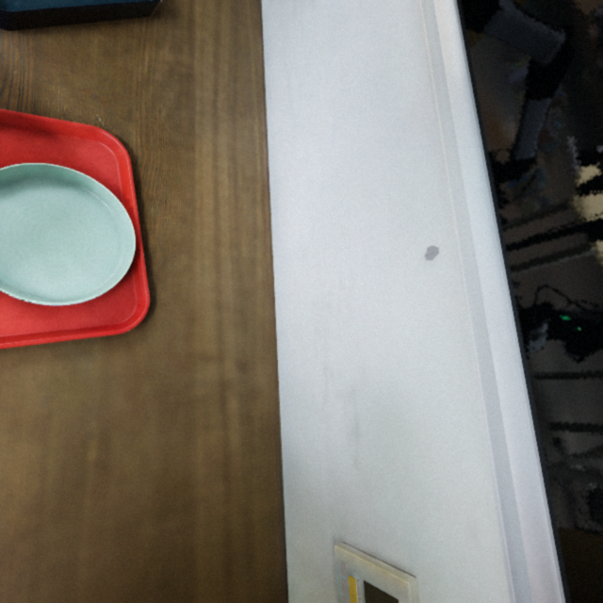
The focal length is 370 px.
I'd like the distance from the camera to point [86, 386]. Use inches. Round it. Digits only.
19
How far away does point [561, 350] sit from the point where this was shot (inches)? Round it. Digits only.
13
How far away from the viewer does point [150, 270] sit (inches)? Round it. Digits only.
22
